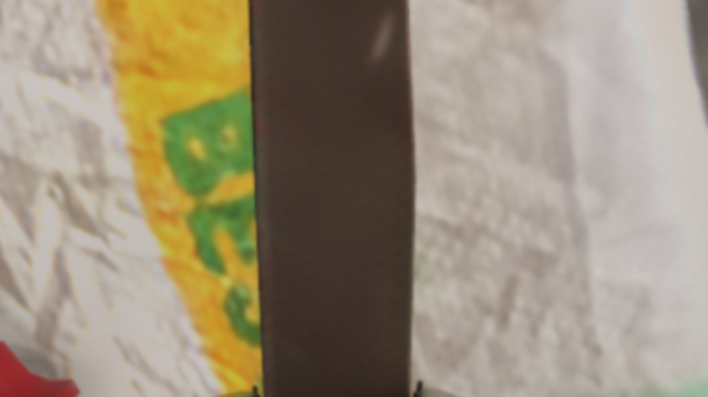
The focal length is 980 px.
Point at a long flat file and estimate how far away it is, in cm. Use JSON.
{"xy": [310, 217], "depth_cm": 14.8}
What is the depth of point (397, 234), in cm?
14.9
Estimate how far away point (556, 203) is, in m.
0.217
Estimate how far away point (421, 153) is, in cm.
21.3
